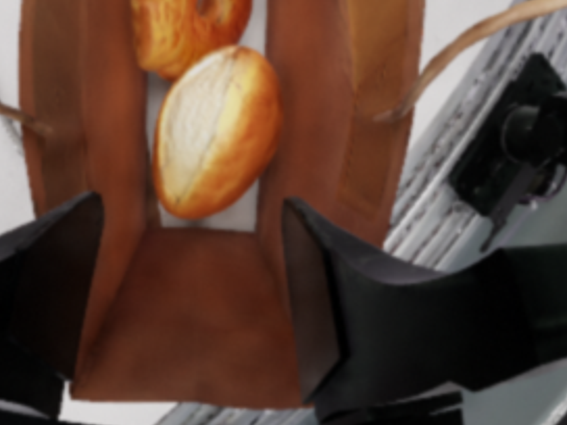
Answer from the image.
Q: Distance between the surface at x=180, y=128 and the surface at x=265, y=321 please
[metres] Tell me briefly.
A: About 0.147m, straight-line.
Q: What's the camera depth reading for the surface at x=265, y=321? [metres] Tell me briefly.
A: The camera is 0.249m from the surface at x=265, y=321.
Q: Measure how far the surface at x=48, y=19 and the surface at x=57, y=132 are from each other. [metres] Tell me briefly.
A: Just about 0.047m.
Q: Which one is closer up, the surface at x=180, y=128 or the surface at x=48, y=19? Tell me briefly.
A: The surface at x=48, y=19, it seems.
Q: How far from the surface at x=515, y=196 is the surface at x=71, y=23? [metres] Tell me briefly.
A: Straight line: 0.491m.
